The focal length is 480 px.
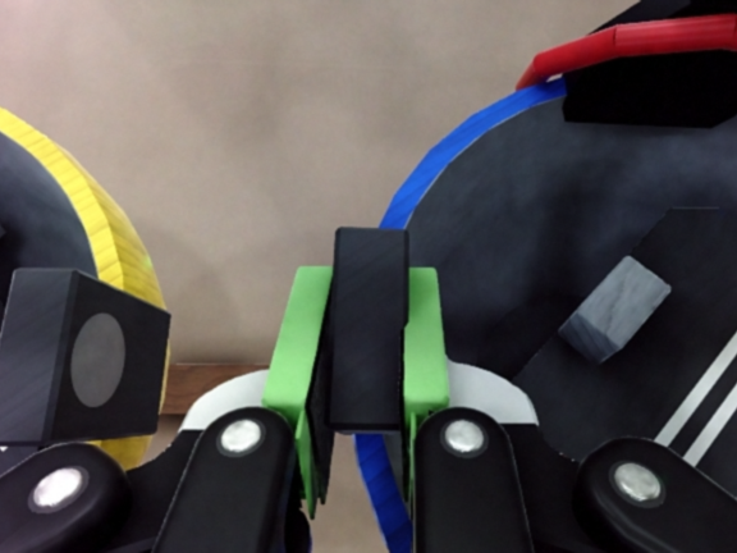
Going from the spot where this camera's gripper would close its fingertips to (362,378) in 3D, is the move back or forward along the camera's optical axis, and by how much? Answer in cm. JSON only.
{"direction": "back", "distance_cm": 2.7}

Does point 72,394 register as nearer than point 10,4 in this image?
Yes

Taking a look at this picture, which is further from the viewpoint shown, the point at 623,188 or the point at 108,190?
the point at 108,190

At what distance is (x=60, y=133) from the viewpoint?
0.979ft

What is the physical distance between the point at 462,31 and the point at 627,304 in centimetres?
26.0

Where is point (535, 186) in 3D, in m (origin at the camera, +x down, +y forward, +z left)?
(-0.030, 0.156, -0.055)

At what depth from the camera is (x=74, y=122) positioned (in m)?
0.300

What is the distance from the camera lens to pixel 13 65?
0.312 metres

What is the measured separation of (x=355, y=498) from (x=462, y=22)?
11.54 inches

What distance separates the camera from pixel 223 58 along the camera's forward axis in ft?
1.016

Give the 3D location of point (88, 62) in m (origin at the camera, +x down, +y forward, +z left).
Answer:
(-0.132, 0.311, 0.171)

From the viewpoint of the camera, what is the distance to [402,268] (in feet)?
0.268

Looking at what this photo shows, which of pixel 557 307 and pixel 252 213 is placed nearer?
pixel 557 307

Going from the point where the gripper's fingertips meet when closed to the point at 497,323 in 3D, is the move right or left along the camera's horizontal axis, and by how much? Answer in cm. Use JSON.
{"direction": "right", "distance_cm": 4.8}

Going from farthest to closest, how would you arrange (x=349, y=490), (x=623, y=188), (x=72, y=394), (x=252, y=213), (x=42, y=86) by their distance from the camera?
(x=42, y=86) → (x=252, y=213) → (x=349, y=490) → (x=623, y=188) → (x=72, y=394)

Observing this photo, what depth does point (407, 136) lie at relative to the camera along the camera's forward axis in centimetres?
29.2

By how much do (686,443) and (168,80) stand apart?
321mm

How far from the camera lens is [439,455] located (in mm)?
55

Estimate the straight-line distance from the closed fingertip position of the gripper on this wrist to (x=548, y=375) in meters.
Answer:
0.052

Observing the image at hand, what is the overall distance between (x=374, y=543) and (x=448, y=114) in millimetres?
241

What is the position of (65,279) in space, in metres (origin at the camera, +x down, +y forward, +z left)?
(0.001, 0.100, 0.060)

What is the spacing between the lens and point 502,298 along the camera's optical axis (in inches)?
7.01

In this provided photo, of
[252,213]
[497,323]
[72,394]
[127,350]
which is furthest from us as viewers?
[252,213]

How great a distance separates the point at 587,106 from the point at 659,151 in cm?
3.5

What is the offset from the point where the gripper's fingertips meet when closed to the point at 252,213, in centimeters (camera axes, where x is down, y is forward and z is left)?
(-4.3, 17.9, 6.6)

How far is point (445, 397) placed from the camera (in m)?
0.066

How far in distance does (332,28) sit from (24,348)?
28.1 cm
